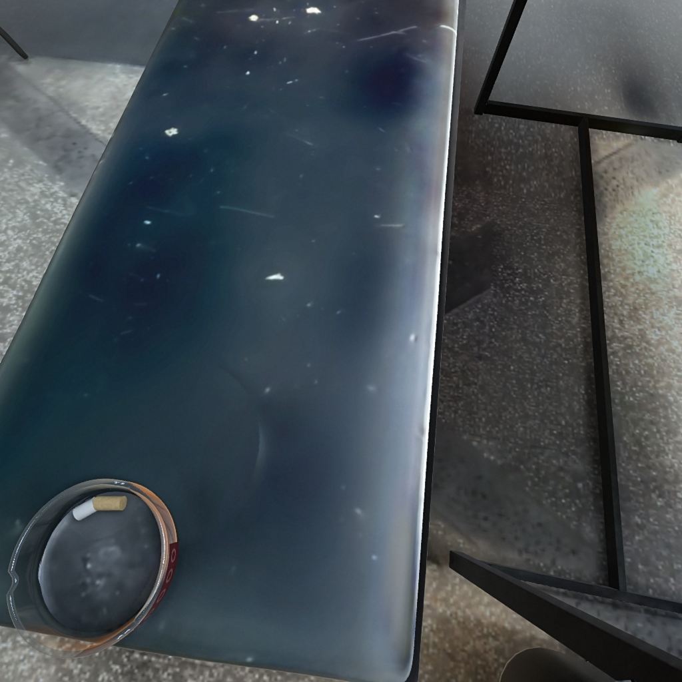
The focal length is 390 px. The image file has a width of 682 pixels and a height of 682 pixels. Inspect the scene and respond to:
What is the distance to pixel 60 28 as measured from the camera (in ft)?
4.151

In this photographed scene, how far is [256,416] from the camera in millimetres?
331

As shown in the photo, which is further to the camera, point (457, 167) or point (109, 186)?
point (457, 167)

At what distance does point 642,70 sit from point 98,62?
169.9 centimetres

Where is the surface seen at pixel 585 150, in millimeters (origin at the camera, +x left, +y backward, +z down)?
(-664, -1058, -517)

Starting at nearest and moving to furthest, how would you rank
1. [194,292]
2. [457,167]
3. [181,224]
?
[194,292] < [181,224] < [457,167]

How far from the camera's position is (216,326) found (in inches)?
14.27

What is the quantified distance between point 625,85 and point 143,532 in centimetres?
165.1

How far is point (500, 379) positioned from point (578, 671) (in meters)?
0.488

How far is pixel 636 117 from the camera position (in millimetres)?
1146

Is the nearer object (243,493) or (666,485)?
(243,493)

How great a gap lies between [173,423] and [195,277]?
143 millimetres

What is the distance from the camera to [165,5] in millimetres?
1317

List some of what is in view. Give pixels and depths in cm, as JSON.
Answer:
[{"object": "clear round ashtray", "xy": [88, 593], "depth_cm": 28.2}]

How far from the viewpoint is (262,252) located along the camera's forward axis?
391mm

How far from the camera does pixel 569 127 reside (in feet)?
3.695

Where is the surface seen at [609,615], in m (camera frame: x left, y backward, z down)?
(-0.473, -0.687, 0.485)

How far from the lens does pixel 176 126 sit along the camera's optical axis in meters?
0.457
